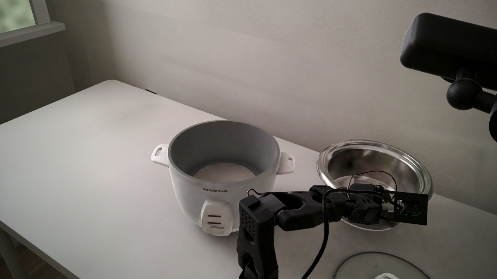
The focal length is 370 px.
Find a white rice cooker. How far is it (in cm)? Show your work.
Pixel: (232, 159)
Edge pixels: (180, 206), (257, 125)
Size in pixels = √((257 - 180)² + (206 - 125)²) = 112 px
True size ≈ 23.3 cm
Distance = focal length · true size / size in pixels = 370 · 23.3 / 112 = 77.0 cm
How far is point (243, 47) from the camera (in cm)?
103.6
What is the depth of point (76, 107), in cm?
116.8
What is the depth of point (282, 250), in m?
0.721
